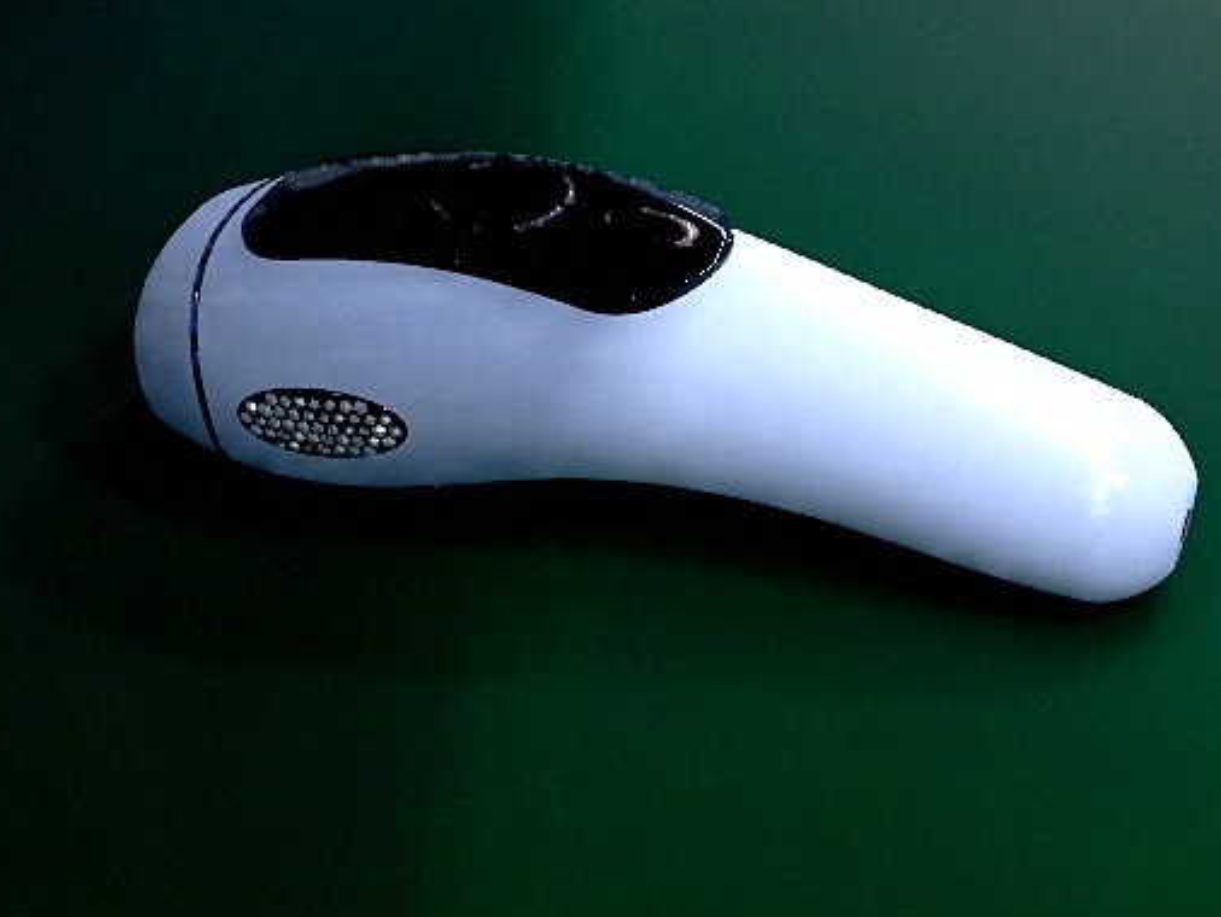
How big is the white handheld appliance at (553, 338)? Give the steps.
Actual size ≈ 18.8 cm
Endpoints: (147, 276), (1177, 435)
Apparent size = sqrt((1177 - 147)^2 + (435 - 276)^2) = 1042 px
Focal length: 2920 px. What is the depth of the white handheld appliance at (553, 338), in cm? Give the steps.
Depth = focal length * actual size / apparent size = 2920 * 18.8 / 1042 = 52.7 cm
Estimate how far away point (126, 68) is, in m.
0.71
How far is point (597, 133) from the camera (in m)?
0.67
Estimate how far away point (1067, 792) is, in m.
0.47
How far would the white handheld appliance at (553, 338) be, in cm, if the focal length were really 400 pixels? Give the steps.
Depth = focal length * actual size / apparent size = 400 * 18.8 / 1042 = 7.2 cm
